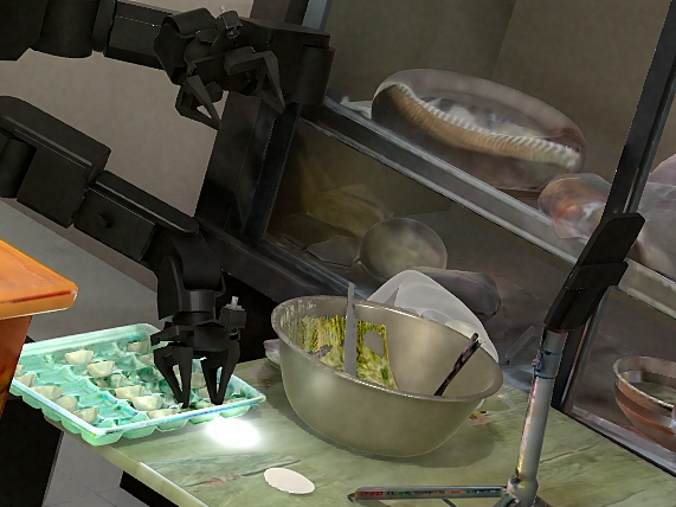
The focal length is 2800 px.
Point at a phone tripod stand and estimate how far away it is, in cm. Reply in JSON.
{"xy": [566, 313], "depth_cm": 331.6}
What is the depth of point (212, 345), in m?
3.598
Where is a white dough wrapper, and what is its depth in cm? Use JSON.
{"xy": [276, 480], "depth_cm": 350.9}
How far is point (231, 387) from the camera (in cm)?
369.7
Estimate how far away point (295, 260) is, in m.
4.331
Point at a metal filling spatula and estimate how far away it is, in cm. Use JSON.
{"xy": [351, 316], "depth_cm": 382.9}
